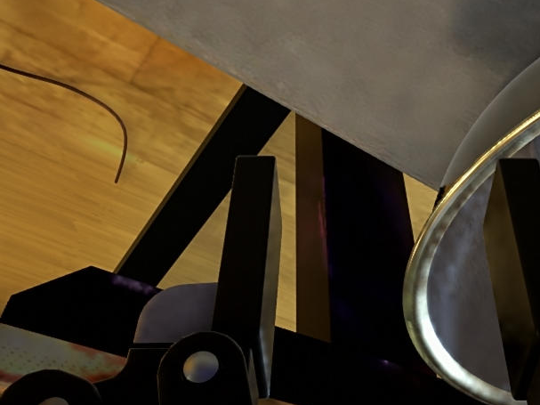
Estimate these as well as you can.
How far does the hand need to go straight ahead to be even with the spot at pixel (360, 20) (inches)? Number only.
4.5

